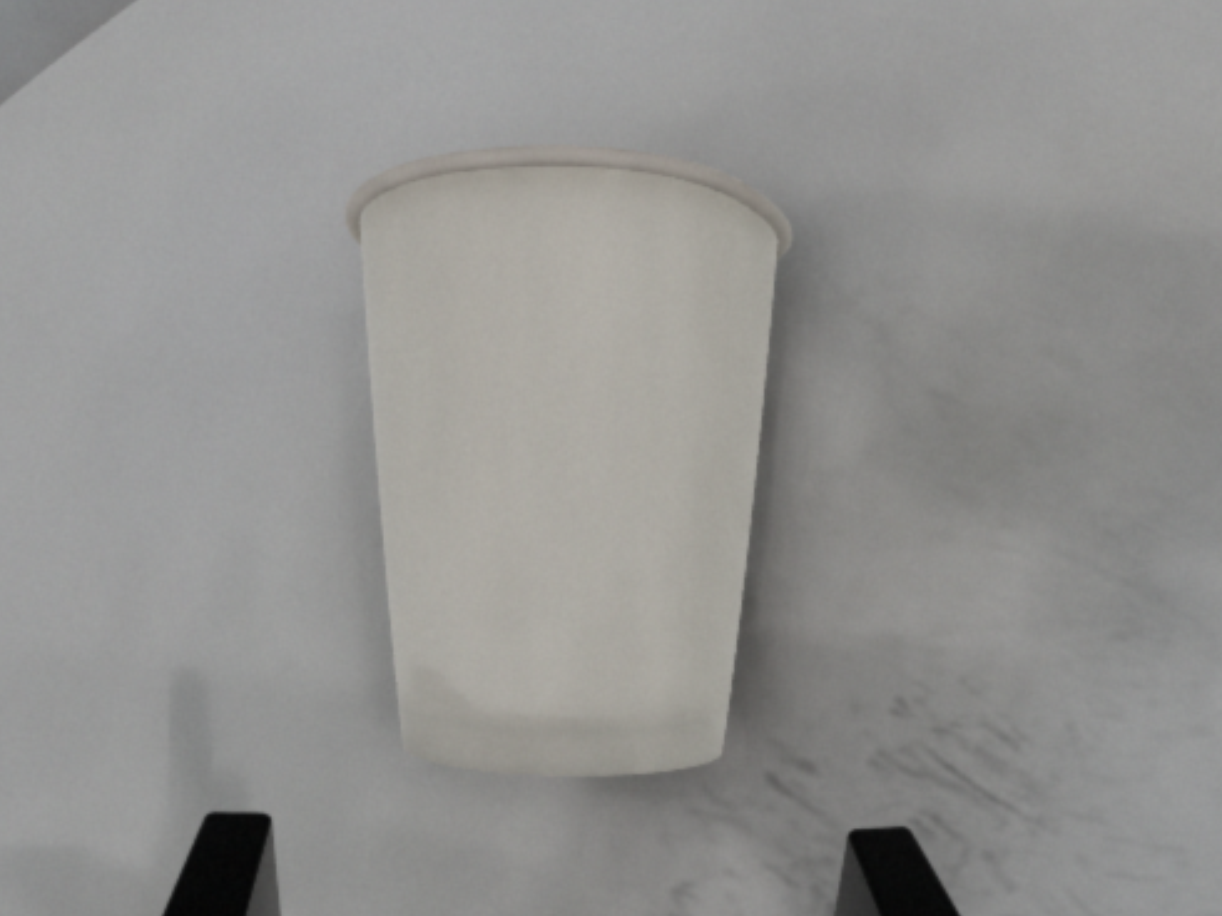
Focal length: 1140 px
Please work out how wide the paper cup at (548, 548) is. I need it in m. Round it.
~0.06 m
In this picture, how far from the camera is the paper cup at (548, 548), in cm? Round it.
~15 cm
